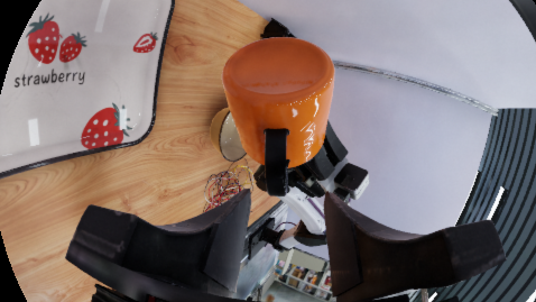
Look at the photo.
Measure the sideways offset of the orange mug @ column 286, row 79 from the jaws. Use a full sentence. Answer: Taken left-right from the claw, the orange mug @ column 286, row 79 is located 0.3 cm to the left.
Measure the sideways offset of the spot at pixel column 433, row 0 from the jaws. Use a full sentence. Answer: Taken left-right from the claw, the spot at pixel column 433, row 0 is located 22.6 cm to the right.
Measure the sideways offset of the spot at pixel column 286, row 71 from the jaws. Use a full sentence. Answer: Taken left-right from the claw, the spot at pixel column 286, row 71 is located 0.3 cm to the left.
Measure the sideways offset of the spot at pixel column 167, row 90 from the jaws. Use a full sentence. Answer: Taken left-right from the claw, the spot at pixel column 167, row 90 is located 21.7 cm to the left.
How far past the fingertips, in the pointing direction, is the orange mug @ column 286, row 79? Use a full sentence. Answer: The along-axis distance from the fingertips to the orange mug @ column 286, row 79 works out to 4.4 cm.
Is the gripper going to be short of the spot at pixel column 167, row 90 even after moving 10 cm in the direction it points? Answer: Yes.
